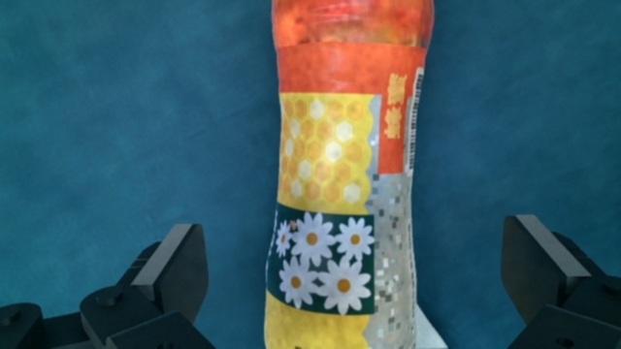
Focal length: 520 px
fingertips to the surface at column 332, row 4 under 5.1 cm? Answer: No.
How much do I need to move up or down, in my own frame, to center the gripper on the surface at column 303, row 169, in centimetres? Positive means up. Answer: +0.6
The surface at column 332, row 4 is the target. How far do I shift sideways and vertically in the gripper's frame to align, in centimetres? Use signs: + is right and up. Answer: [-0.7, +6.7]
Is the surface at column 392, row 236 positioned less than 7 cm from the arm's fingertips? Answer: Yes.
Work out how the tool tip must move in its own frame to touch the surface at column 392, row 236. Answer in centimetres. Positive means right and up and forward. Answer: [+1.8, -2.0, +4.9]
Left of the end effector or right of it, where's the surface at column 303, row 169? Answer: left
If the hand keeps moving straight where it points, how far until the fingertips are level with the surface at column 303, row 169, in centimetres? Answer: 5.3
